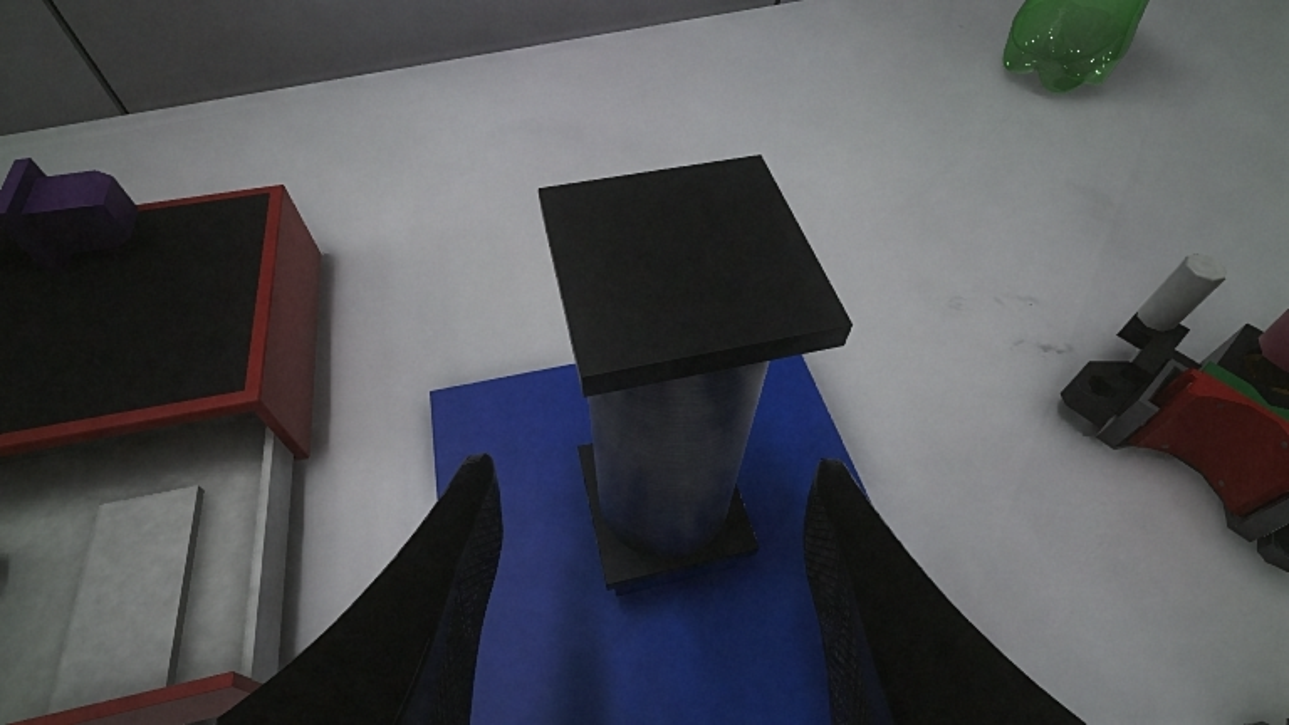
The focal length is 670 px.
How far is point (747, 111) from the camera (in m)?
0.38
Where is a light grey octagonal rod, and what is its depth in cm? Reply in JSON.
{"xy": [1160, 312], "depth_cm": 24.9}
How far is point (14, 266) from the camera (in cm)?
25.1
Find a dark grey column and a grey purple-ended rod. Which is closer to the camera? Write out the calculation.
Dark grey column: at (737, 255), depth ≈ 12.0 cm
Grey purple-ended rod: at (47, 213), depth ≈ 23.3 cm
Compare the depths: 12.0 < 23.3
Closer to the camera: dark grey column
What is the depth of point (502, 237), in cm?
32.2
